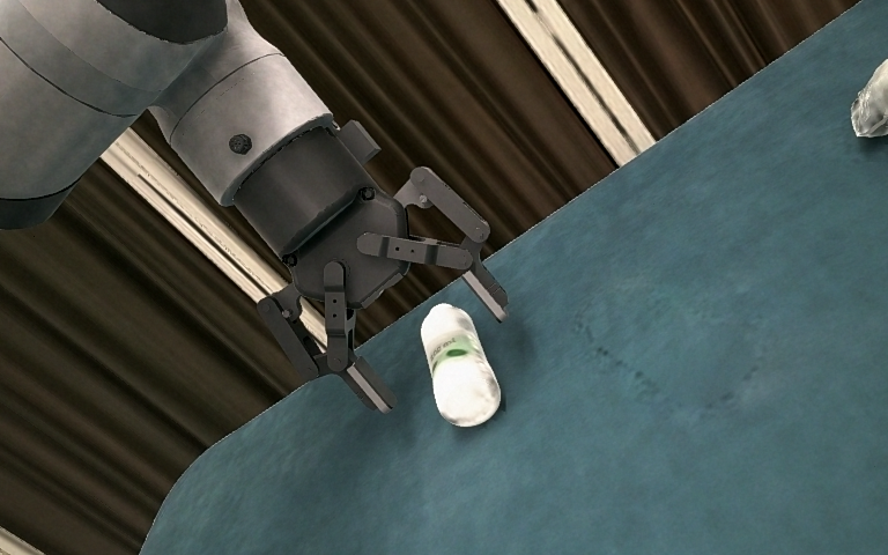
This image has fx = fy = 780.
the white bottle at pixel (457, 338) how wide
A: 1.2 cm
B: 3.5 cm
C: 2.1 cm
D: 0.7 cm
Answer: B
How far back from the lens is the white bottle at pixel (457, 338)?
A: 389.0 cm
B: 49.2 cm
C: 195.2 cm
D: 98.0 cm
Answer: B
